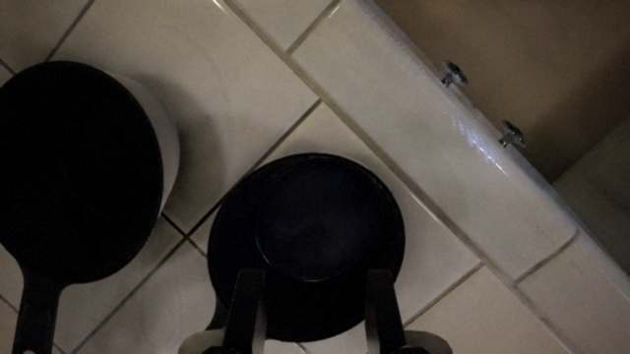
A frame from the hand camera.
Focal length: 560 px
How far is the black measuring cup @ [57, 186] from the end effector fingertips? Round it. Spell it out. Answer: seven inches
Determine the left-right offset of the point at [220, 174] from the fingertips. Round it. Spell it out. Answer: left: two inches
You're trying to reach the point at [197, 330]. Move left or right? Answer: left
